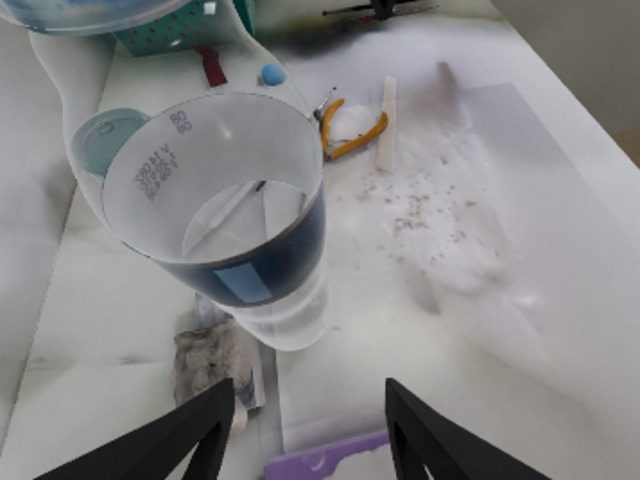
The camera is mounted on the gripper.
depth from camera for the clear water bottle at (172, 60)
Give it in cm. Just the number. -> 4.4
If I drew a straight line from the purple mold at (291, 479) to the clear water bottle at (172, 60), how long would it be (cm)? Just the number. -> 20.4
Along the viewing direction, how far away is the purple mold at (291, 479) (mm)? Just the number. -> 167
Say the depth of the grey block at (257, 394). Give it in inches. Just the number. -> 7.4
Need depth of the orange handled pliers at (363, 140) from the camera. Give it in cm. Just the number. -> 29.6
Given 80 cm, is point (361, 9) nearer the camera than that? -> Yes
